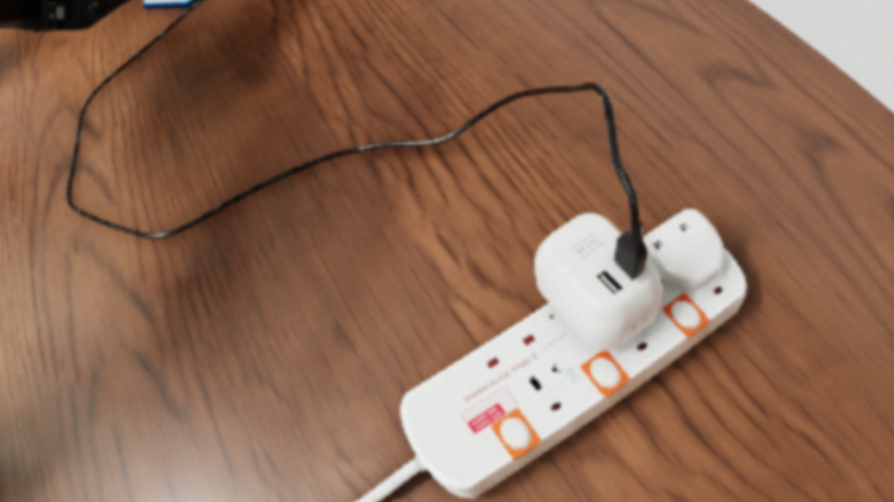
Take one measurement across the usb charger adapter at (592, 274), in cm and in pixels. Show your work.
True size ≈ 6.7 cm
Endpoints: (554, 231), (642, 330)
Size in pixels = √((642 - 554)² + (330 - 231)²) = 132 px
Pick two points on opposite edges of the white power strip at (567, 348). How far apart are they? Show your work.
True size ≈ 6.4 cm
Endpoints: (542, 307), (606, 409)
Size in pixels = √((606 - 542)² + (409 - 307)²) = 120 px
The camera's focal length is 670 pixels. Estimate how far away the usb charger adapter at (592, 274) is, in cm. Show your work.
Distance from the camera = focal length × true size / size in pixels = 670 × 6.7 / 132 = 34.0 cm
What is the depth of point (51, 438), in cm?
36.5
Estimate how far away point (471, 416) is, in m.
0.325
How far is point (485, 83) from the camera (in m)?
0.492
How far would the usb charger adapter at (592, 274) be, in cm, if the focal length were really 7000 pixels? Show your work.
Distance from the camera = focal length × true size / size in pixels = 7000 × 6.7 / 132 = 355.3 cm
